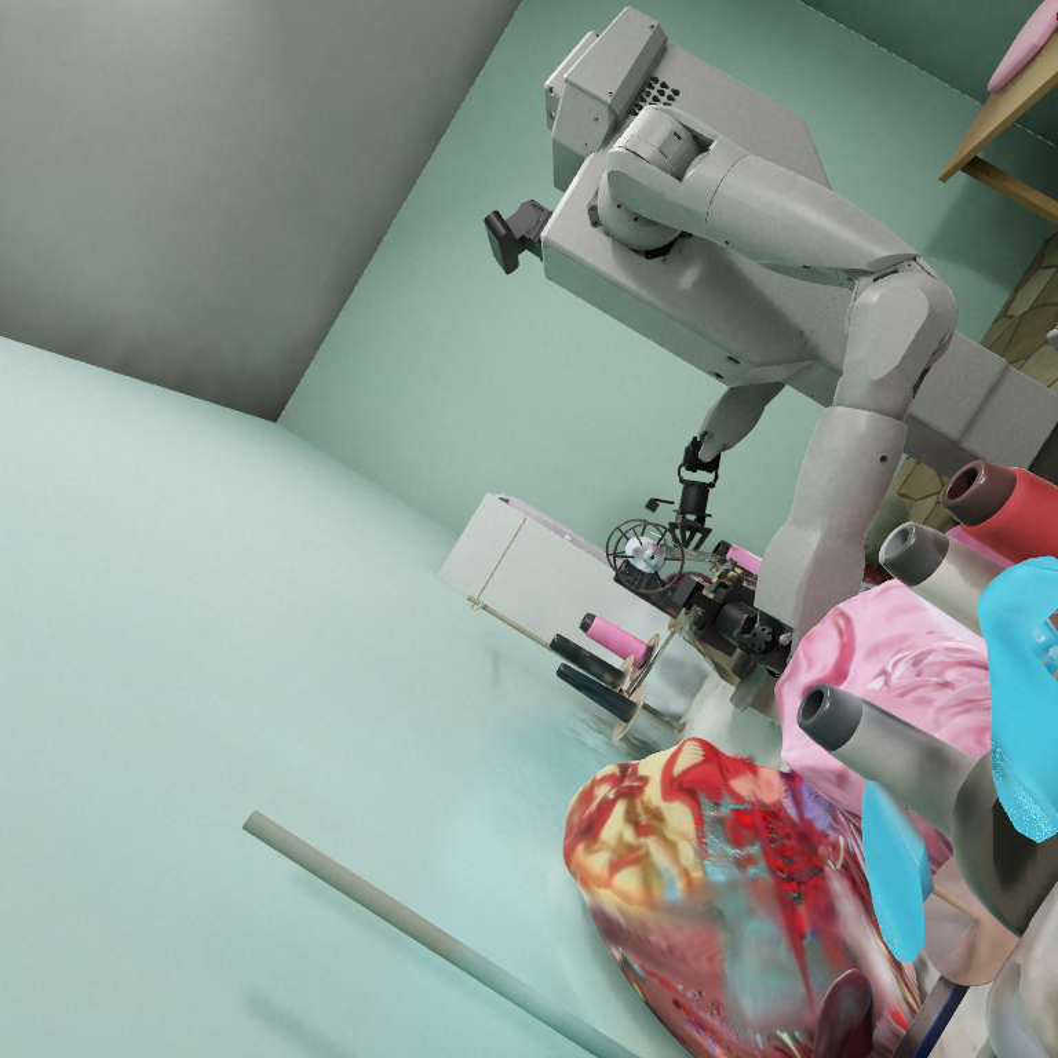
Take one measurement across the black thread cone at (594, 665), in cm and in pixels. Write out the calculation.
Actual size ≈ 17.1 cm
Opposite edges: (552, 639), (621, 682)
Size in pixels = √((621 - 552)² + (682 - 639)²) = 81 px
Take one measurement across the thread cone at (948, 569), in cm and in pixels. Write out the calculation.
Actual size ≈ 4.4 cm
Opposite edges: (927, 601), (965, 544)
Size in pixels = √((965 - 927)² + (601 - 544)²) = 69 px
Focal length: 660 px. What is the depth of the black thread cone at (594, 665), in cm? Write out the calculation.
Depth = focal length × actual size / size in pixels = 660 × 17.1 / 81 = 139.3 cm
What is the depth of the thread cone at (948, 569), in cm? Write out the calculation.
Depth = focal length × actual size / size in pixels = 660 × 4.4 / 69 = 42.1 cm
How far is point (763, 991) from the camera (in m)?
0.574
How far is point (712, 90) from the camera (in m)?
1.086
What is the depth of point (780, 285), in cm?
108.7
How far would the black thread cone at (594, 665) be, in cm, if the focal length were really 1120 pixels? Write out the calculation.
Depth = focal length × actual size / size in pixels = 1120 × 17.1 / 81 = 236.4 cm
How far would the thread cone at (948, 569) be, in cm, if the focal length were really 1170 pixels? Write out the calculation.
Depth = focal length × actual size / size in pixels = 1170 × 4.4 / 69 = 74.6 cm
